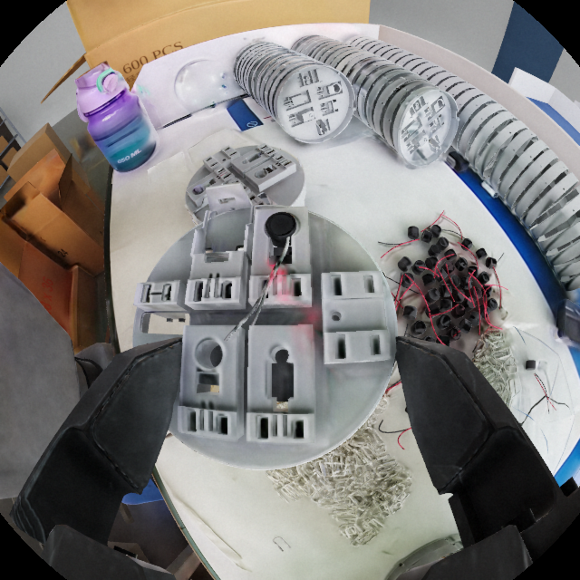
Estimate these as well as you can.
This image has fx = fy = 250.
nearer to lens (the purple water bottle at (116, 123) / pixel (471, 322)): Pixel (471, 322)
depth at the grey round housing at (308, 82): 229 mm
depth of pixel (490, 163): 254 mm
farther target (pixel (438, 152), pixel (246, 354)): Pixel (438, 152)
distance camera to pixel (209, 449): 74 mm
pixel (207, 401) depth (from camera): 73 mm
